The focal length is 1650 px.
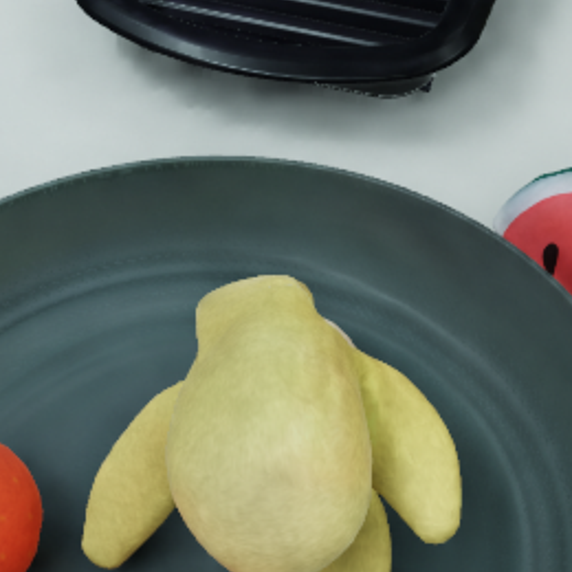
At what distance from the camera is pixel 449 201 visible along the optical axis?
563mm

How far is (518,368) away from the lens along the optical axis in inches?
19.51

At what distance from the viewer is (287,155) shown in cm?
58.1

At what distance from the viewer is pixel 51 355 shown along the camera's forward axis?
51.4cm

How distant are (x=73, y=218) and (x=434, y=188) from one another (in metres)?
0.13

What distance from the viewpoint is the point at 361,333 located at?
517 mm

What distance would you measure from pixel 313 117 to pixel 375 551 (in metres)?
0.20

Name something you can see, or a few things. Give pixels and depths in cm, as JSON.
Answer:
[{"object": "yellow toy banana", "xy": [256, 408], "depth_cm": 38.5}]

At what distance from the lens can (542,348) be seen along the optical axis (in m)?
0.49

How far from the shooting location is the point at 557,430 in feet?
1.58

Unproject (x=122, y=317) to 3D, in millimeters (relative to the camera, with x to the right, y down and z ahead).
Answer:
(-52, 10, 524)

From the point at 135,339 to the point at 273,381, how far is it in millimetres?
137

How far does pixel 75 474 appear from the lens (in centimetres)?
48.3

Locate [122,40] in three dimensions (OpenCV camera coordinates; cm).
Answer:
(-6.2, -9.3, 62.6)
